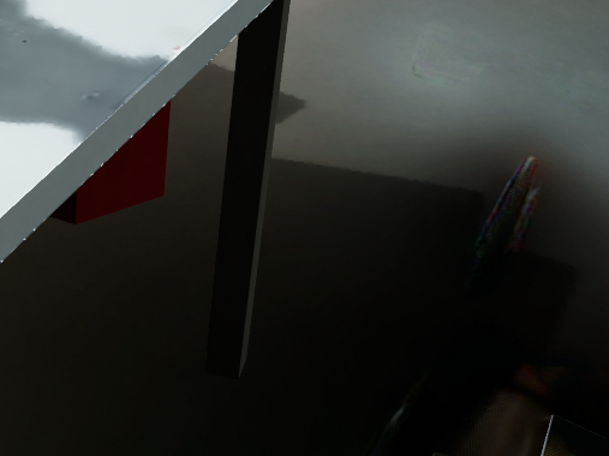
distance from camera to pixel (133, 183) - 51.9 inches
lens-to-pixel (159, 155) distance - 51.9 inches
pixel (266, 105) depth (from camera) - 39.0 inches
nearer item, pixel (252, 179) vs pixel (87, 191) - Pixel (252, 179)
